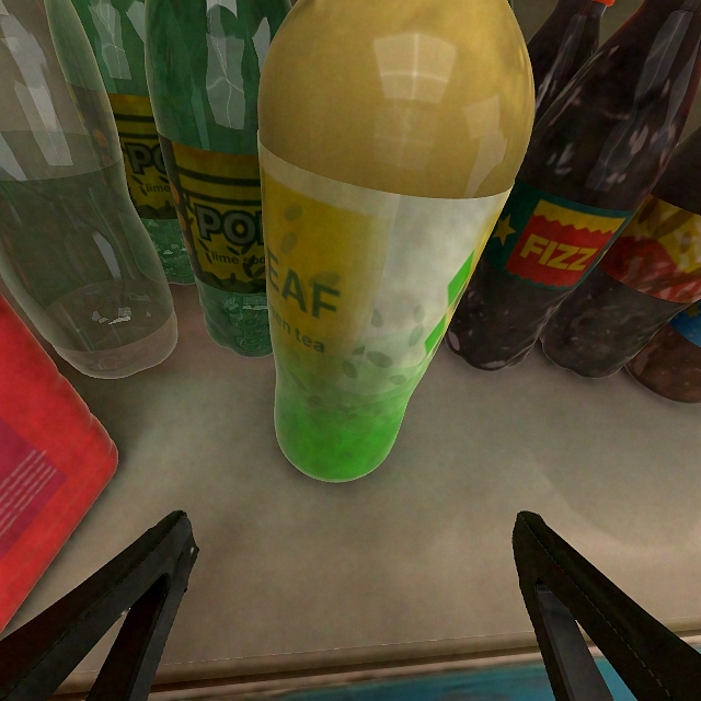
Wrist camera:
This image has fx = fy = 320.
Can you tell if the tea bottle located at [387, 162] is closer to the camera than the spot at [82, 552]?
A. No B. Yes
B
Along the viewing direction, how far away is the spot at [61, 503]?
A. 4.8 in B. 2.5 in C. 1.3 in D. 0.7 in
A
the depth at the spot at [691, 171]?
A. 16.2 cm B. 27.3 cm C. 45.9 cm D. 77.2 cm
A
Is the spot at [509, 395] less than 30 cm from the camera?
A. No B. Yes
B
